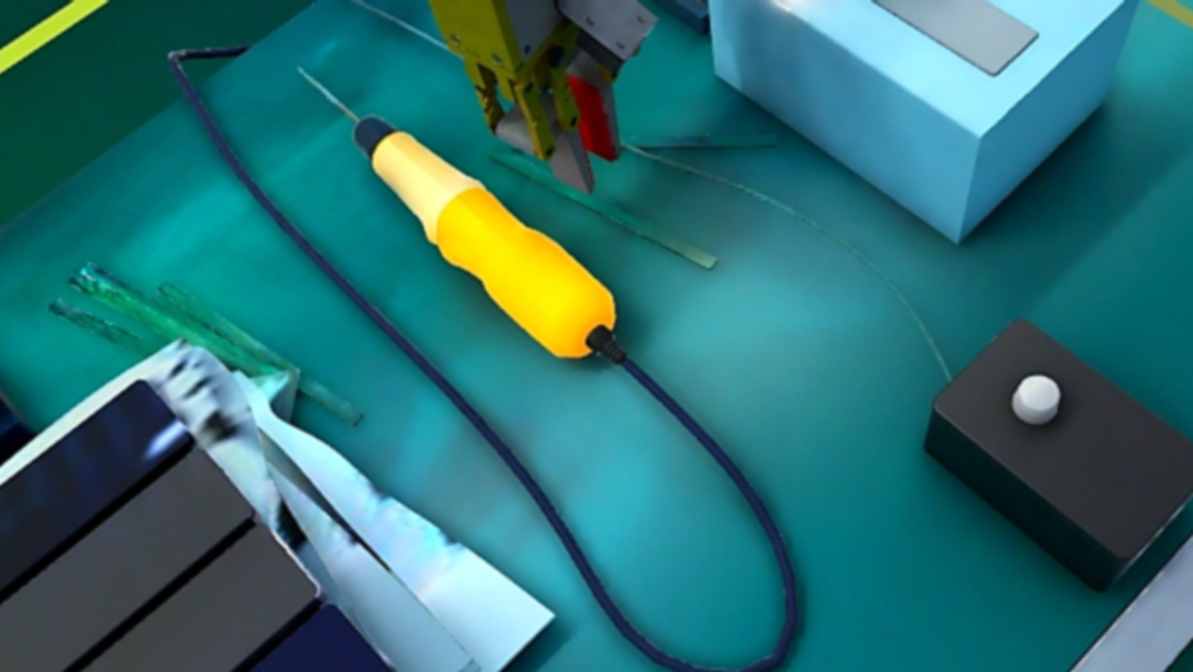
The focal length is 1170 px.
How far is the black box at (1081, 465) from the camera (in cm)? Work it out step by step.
Actual size ≈ 11.0 cm
Edges: (963, 368), (1161, 531)
Size in pixels = sqrt((1161 - 963)^2 + (531 - 368)^2) = 256 px
Distance = focal length * actual size / size in pixels = 1170 * 11.0 / 256 = 50.3 cm
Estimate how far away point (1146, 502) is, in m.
0.505
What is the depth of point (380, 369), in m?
0.624
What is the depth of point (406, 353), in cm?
62.2
